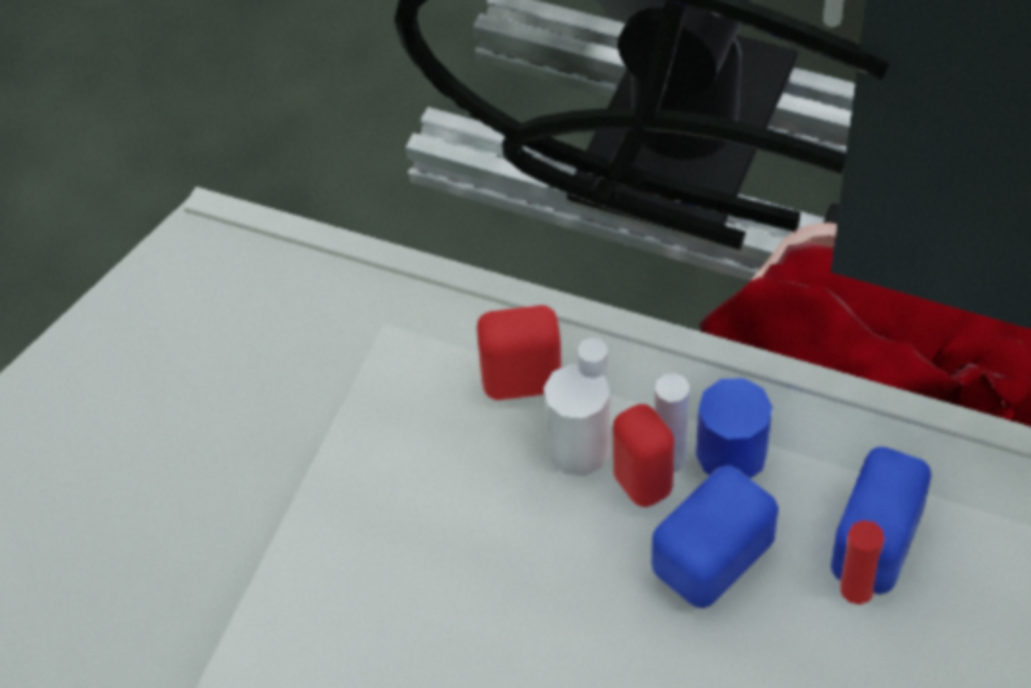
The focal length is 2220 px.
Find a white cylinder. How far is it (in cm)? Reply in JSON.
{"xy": [573, 432], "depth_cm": 53.2}
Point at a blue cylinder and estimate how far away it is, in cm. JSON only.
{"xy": [727, 428], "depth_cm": 52.7}
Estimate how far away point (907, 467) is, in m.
0.515
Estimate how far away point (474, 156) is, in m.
1.135
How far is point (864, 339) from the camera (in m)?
0.758
